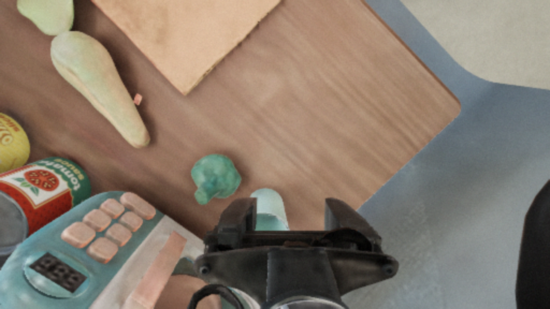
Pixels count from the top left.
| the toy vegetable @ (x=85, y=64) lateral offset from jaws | left 17.5 cm |
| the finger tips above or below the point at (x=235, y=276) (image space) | above |
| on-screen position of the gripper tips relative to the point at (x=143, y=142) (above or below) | below |
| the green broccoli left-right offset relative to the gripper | left 7.0 cm |
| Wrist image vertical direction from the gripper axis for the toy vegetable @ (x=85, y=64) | up |
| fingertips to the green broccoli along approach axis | 6.6 cm |
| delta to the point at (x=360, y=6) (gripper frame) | right 6.9 cm; up 16.4 cm; forward 9.3 cm |
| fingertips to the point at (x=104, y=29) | left 17.5 cm; up 14.5 cm; forward 9.6 cm |
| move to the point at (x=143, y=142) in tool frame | left 14.3 cm; up 3.7 cm; forward 8.3 cm |
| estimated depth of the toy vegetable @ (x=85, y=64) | 23.8 cm |
